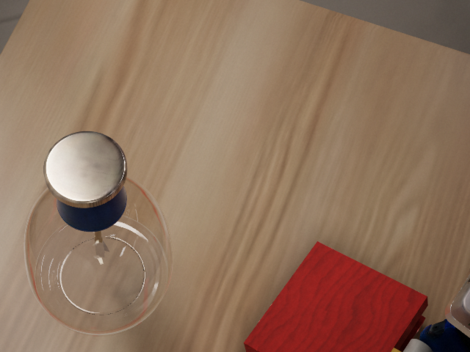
the stopper at 91,171 width estimate: 1.8 inches
camera-to-stopper at 91,171 distance: 28.2 inches
